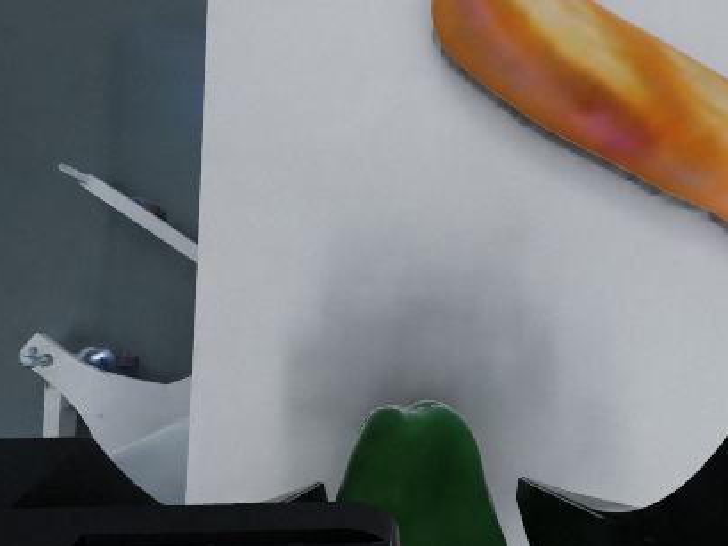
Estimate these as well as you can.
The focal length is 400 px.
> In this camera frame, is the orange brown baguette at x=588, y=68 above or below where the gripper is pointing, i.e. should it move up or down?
up
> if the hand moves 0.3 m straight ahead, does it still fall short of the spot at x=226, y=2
no
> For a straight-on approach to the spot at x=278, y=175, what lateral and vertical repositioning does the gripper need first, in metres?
0.068 m left and 0.103 m up
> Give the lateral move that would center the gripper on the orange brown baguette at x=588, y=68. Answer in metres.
0.072 m right
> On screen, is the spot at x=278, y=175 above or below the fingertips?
above
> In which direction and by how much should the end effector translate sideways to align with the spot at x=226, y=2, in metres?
0.093 m left
